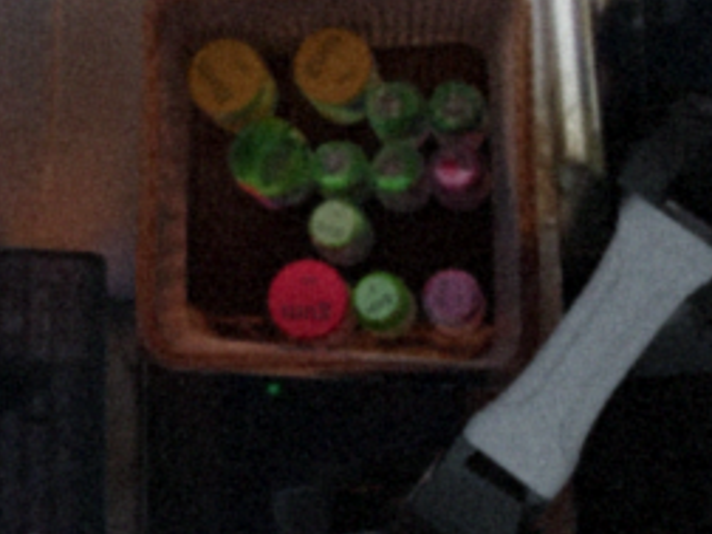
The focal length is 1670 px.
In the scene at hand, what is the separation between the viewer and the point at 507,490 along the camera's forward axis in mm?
1015

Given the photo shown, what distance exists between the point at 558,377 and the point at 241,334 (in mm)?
491

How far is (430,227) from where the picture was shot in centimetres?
142.7

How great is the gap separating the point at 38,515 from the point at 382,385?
1.126 ft

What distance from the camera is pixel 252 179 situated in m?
1.36

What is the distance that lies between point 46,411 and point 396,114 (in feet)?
1.22

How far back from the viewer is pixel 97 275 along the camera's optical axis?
4.068ft

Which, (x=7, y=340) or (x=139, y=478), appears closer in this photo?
(x=7, y=340)

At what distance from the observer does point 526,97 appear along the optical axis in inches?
49.59

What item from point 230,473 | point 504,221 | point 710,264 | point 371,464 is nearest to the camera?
point 710,264

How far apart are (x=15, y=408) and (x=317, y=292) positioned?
267mm

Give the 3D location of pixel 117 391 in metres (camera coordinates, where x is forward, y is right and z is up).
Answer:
(1.429, -0.205, -0.107)

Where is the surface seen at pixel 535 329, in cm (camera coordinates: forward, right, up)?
(123.5, 13.1, -4.5)

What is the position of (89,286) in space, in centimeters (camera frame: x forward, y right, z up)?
(123.5, -19.8, -1.5)

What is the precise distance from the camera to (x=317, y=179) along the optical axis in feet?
4.47

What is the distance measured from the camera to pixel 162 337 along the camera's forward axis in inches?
50.20

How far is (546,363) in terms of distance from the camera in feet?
3.28

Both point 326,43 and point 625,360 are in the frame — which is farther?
point 326,43

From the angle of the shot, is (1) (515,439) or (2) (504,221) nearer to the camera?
(1) (515,439)

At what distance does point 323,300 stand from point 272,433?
5.98 inches

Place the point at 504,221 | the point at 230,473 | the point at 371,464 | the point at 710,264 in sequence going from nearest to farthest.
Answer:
the point at 710,264
the point at 371,464
the point at 504,221
the point at 230,473

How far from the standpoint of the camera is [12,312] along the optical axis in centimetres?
122.6
